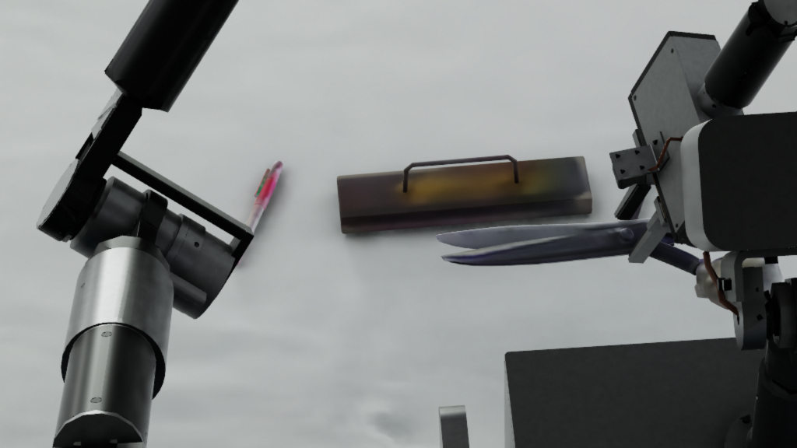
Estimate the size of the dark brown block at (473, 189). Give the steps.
Real span ≈ 22.9 cm
Opposite edges: (338, 201), (589, 180)
Span in the image = √((589 - 338)² + (201 - 180)²) = 252 px
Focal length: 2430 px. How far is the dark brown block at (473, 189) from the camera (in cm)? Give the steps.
Distance from the camera = focal length × real span / span in the image = 2430 × 22.9 / 252 = 220.8 cm
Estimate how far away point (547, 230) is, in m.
2.028
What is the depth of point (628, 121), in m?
2.300
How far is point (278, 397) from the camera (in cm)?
206.8
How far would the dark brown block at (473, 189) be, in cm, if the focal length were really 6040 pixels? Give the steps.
Distance from the camera = focal length × real span / span in the image = 6040 × 22.9 / 252 = 548.9 cm
